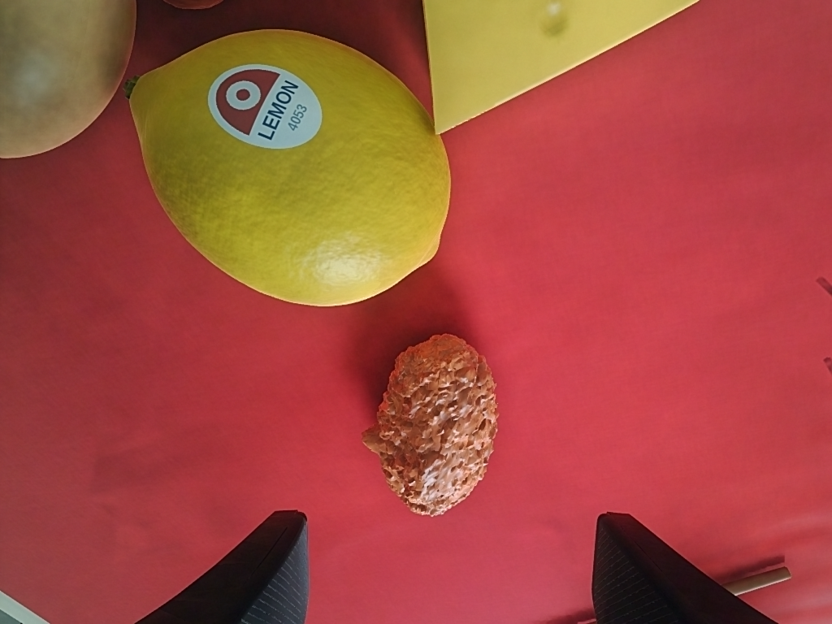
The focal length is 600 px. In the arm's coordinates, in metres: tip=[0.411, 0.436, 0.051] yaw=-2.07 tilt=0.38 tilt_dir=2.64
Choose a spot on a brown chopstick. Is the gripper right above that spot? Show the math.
Brown chopstick: at (737, 589)
Spot straight below the gripper: (445, 380)
Offset right in the image ≈ 0.127 m
Offset up in the image ≈ -0.135 m
Image right, in the arm's axes = (cos(yaw), sin(yaw)) = (cos(-2.07), sin(-2.07)) = (-0.479, -0.878)
Image up, in the arm's axes = (-sin(yaw), cos(yaw)) = (0.878, -0.479)
Move = offset right · image right + offset up · image up = 0.127 · (-0.479, -0.878) + (-0.135) · (0.878, -0.479) = (-0.179, -0.047) m
Goal = tip + move = (0.411, 0.436) + (-0.179, -0.047) = (0.232, 0.389) m
Length of the move = √((-0.179)² + (-0.047)²) = 0.185 m
Lined up (within 0.02 m)? 0.185 ≥ 0.02, so no
